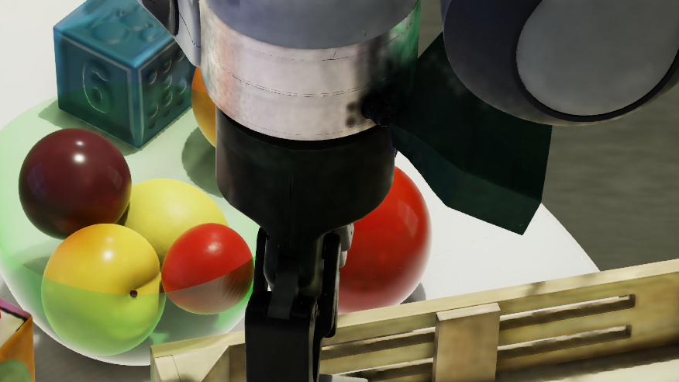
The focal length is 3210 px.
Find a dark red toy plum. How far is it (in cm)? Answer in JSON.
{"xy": [65, 188], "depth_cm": 152.3}
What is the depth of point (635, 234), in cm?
322.6
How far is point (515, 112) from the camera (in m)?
1.194
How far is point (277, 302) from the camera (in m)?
1.323
